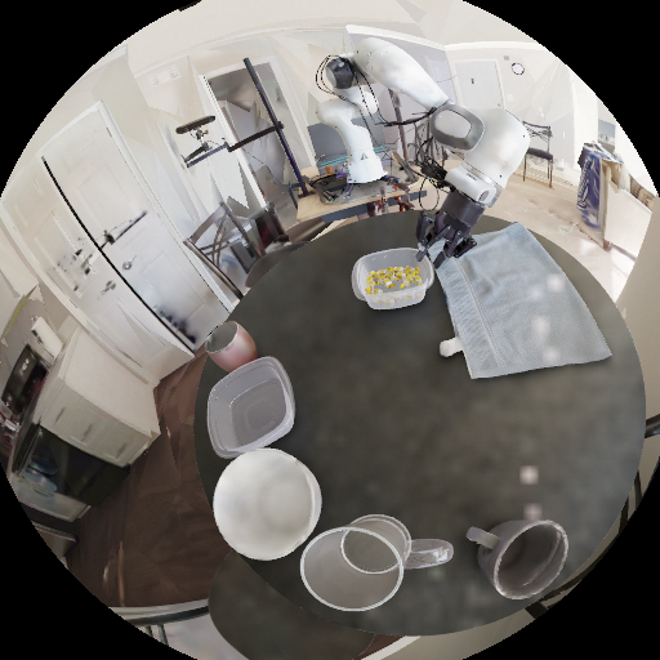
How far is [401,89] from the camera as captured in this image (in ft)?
1.101

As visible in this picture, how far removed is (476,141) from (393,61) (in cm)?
26.6

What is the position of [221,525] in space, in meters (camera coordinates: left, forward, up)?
(0.153, 0.242, -0.274)

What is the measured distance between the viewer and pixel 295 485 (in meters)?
0.323

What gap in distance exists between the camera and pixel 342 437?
36.3 centimetres

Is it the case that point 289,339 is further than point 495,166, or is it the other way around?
point 289,339

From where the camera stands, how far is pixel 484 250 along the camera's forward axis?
517mm

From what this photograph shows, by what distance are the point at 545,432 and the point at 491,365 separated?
0.150m

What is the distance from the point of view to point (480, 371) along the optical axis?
348 mm

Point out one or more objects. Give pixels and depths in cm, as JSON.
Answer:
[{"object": "clear glass mug", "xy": [356, 579], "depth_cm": 17.3}, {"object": "grey mug", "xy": [504, 545], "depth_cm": 12.3}, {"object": "empty clear plastic container", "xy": [246, 420], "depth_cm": 43.2}, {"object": "chair", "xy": [253, 279], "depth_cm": 135.1}, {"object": "towel", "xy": [552, 325], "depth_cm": 33.7}, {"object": "bowl", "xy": [258, 500], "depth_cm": 31.5}]

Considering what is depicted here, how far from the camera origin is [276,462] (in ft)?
1.093

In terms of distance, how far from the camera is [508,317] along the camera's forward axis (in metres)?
0.385

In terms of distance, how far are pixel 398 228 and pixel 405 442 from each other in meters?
0.617

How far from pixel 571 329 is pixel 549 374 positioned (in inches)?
4.92

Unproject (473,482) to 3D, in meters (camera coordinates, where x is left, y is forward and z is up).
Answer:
(-0.199, 0.252, -0.211)

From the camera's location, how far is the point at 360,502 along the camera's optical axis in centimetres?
28.8

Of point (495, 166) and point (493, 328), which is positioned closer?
point (495, 166)

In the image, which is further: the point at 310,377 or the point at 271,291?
the point at 271,291
